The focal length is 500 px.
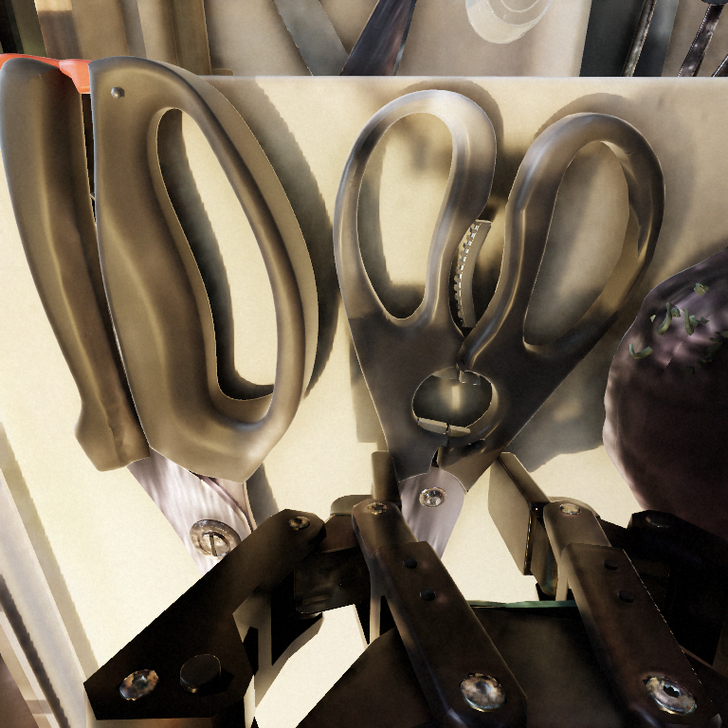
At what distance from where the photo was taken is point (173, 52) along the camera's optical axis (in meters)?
0.24

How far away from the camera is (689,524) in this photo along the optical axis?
4.56 inches

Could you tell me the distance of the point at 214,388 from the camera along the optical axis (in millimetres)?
147

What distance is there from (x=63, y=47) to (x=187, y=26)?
7.6cm

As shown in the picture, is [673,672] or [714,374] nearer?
[673,672]

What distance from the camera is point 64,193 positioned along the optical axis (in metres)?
0.12

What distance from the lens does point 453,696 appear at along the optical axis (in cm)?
6.5

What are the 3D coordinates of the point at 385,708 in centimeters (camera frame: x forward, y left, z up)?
(7.0, -0.3, -4.9)

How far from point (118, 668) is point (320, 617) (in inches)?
2.06

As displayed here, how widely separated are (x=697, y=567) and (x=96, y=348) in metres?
0.15

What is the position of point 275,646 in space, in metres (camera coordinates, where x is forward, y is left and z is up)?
(0.107, 0.019, -0.061)

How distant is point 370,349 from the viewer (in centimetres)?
13.8

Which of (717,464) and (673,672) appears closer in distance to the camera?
(673,672)

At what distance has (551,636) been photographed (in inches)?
3.32

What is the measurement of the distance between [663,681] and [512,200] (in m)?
0.10

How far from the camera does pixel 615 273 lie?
0.13 metres

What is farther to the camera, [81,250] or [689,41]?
[689,41]
